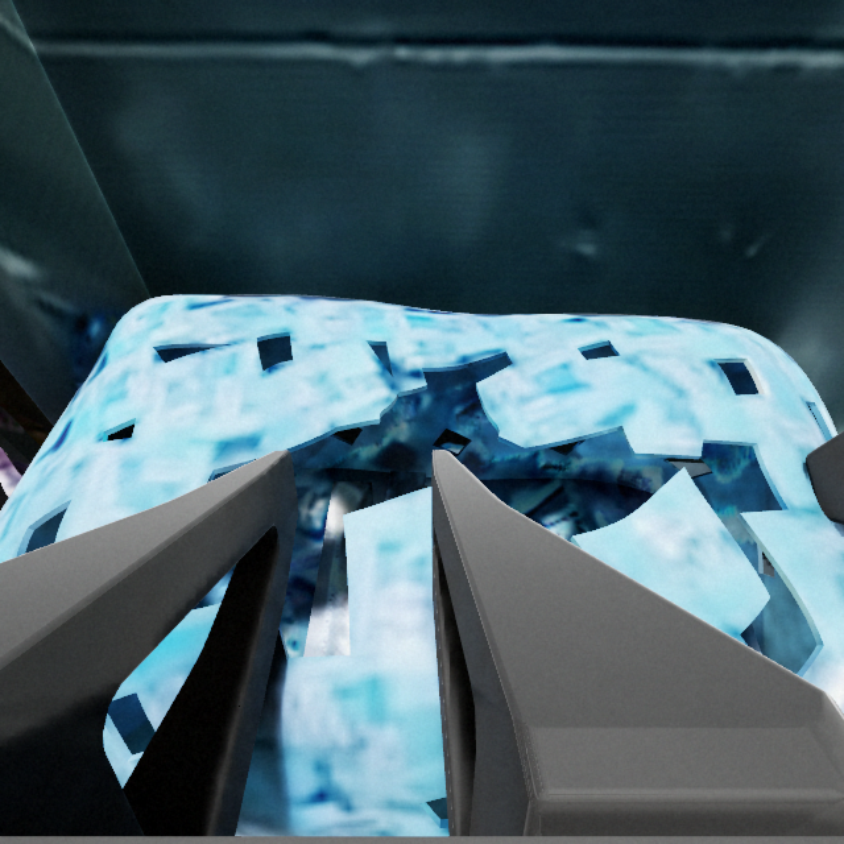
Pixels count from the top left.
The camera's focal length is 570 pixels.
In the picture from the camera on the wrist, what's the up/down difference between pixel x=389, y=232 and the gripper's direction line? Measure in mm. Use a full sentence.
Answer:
In the gripper's frame, pixel x=389, y=232 sits relative to its pointing line, up or down, at 24 mm up.
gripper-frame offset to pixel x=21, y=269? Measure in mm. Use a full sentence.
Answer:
In the end effector's own frame, reaching pixel x=21, y=269 takes a move of 93 mm to the left, 23 mm up and 62 mm forward.
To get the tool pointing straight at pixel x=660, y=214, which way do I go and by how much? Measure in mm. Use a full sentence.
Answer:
The alignment correction needed for pixel x=660, y=214 in the gripper's frame is 81 mm to the right and 31 mm up.
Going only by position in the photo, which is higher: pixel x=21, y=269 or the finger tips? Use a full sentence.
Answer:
In the photo, pixel x=21, y=269 appears higher than the finger tips.
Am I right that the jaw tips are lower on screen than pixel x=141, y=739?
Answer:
No.
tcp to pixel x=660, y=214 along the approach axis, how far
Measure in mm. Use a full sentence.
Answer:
In the pointing direction, the distance still to close between the jaws and pixel x=660, y=214 is 91 mm.
